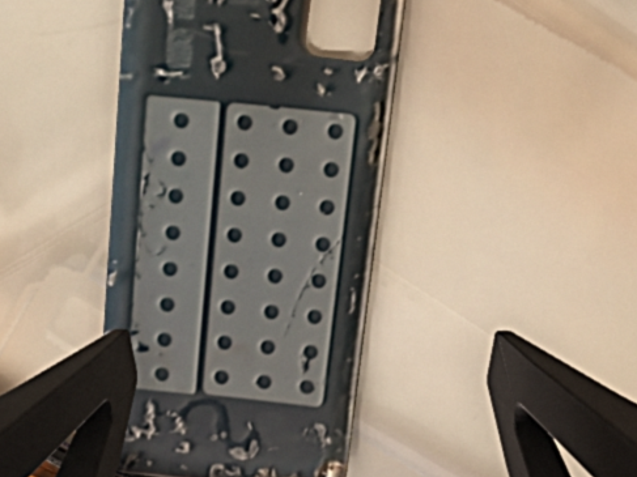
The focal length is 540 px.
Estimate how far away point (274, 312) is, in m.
0.150
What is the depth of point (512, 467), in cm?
10.0
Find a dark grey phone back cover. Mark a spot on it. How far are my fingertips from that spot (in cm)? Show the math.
Where the fingertips would meet: pixel (309, 355), depth ≈ 11.4 cm
Dark grey phone back cover: pixel (249, 369), depth ≈ 15.2 cm
Ahead = object depth - fingertip depth = 15.2 - 11.4 = 3.8 cm
Right of the fingertips ≈ -1.6 cm
Down from the fingertips ≈ 1.5 cm
Distance = √(ahead² + right² + down²) = √(3.8² + (-1.6)² + 1.5²) = 4.4 cm
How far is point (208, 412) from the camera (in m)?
0.154
